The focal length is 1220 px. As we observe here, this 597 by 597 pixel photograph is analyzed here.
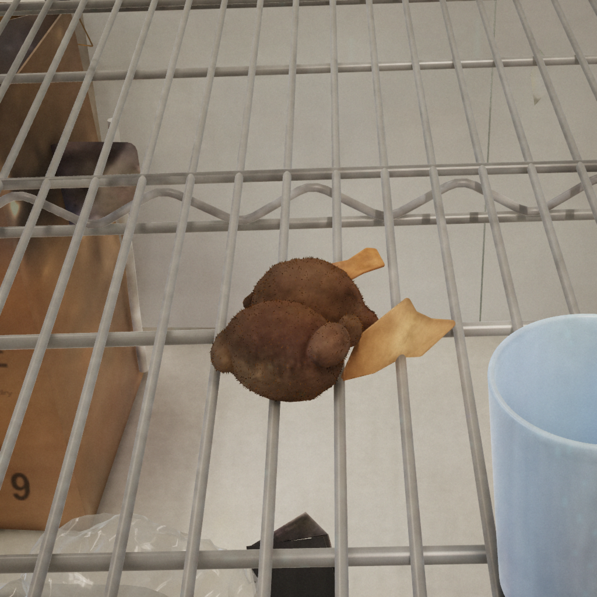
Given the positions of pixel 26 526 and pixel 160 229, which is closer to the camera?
pixel 160 229

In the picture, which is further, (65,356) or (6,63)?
(6,63)

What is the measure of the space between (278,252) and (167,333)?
2.32 inches

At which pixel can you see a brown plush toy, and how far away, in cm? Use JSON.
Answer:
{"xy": [262, 341], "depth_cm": 36.5}

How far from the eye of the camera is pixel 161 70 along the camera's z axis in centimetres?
60.8

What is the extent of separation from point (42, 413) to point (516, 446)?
104.2 cm

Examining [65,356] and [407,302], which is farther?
[65,356]

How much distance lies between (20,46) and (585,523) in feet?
3.961

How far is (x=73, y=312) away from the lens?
131.4 cm

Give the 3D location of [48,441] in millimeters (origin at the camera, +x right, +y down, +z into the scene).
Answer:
(-261, 149, 1275)

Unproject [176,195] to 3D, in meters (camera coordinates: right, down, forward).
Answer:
(-0.051, -0.043, 0.512)

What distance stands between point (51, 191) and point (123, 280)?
0.852 ft

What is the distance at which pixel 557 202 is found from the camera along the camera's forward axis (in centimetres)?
51.0

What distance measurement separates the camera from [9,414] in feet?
4.141

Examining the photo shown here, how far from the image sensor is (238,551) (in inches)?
12.96

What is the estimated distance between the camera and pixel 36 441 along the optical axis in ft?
4.189

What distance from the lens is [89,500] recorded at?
134.3 centimetres

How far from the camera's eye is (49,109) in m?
1.263
